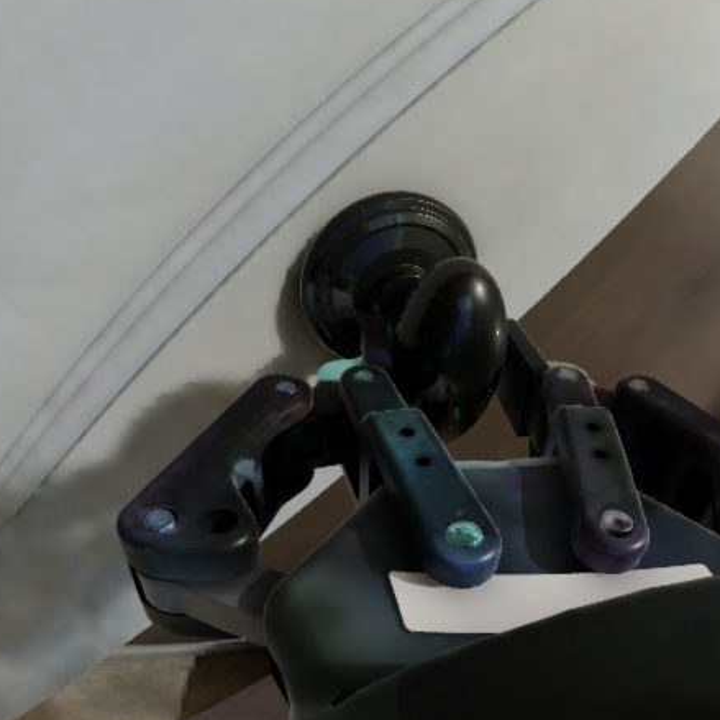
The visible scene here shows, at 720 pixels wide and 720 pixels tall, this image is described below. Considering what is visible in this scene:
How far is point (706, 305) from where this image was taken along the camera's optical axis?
3.925 ft

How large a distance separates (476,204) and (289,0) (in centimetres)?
9.9

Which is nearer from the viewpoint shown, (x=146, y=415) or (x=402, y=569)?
(x=402, y=569)

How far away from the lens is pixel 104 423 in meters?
0.193

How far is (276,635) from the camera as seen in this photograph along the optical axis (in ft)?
0.219

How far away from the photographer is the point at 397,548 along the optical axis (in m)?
0.080

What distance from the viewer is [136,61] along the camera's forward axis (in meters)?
0.141

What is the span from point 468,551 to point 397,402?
0.047 metres

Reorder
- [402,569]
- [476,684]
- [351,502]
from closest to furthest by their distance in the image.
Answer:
[476,684], [402,569], [351,502]

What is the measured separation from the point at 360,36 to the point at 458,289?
0.096m

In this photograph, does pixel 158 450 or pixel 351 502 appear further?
pixel 351 502

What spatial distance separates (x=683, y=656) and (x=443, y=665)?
0.068 feet

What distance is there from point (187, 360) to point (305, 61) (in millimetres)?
113

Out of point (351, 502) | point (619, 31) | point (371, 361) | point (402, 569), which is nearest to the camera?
point (402, 569)

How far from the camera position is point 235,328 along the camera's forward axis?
188mm

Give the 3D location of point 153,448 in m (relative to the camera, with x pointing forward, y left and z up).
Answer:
(0.205, 0.084, -0.037)

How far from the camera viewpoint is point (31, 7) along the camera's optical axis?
12.0 centimetres

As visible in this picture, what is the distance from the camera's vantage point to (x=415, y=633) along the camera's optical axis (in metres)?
0.065

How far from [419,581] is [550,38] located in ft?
0.598

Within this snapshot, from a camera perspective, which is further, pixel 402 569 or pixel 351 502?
pixel 351 502

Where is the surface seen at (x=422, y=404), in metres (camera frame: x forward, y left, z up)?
(0.144, -0.017, -0.012)

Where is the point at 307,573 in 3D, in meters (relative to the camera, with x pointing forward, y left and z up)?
(0.075, 0.008, -0.032)

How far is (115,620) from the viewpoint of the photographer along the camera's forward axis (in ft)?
0.844
